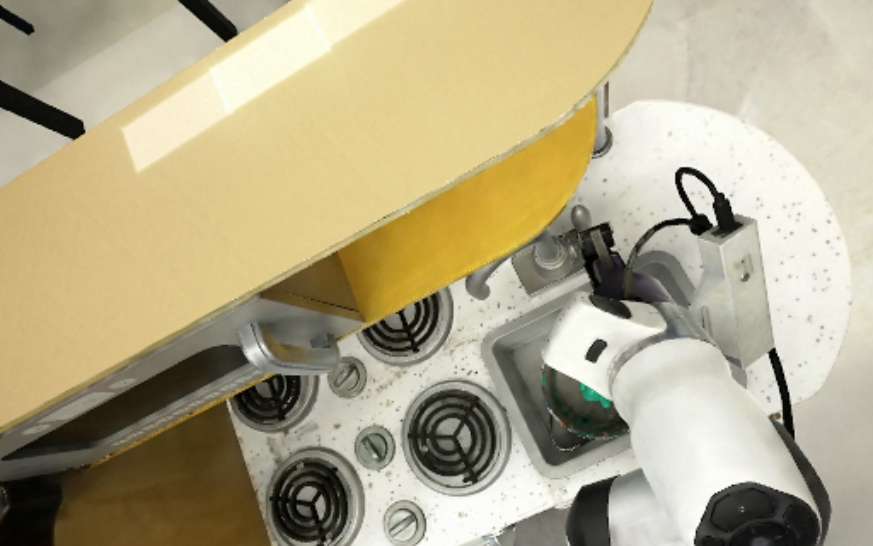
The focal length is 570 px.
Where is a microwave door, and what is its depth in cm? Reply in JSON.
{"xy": [285, 326], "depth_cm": 40.4}
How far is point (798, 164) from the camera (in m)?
0.640
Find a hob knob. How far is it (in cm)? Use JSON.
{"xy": [399, 522], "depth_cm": 67.7}
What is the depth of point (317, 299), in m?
0.420
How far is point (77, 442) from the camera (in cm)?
47.3
